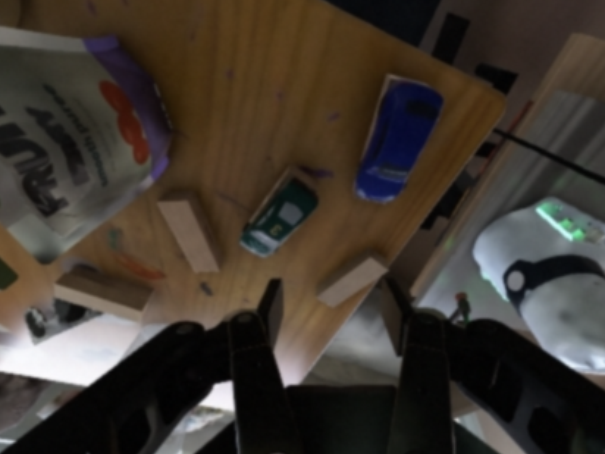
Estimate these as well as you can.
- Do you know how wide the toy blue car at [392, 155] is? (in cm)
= 3.0
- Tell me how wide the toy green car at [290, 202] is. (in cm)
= 2.5
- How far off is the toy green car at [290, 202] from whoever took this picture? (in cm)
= 18.3
